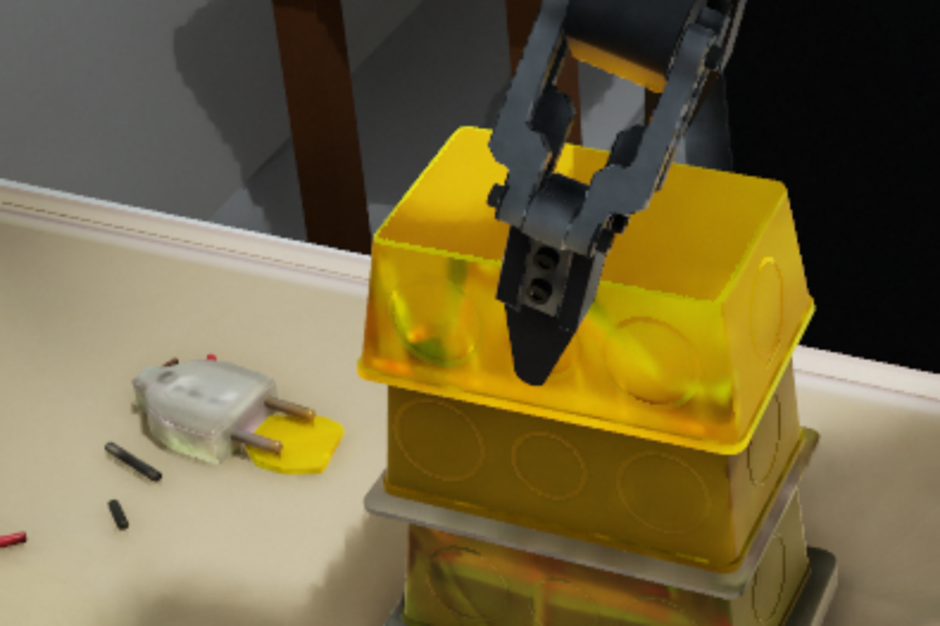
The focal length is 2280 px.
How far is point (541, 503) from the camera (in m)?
0.596
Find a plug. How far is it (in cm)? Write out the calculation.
Pixel: (205, 393)
Edge pixels: (133, 383), (335, 450)
Span in the image = √((335 − 133)² + (450 − 383)²) = 213 px
True span ≈ 7.1 cm
Distance = focal length × true span / span in the image = 2280 × 7.1 / 213 = 76.0 cm
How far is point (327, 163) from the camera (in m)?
2.162
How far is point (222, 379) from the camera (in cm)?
72.8
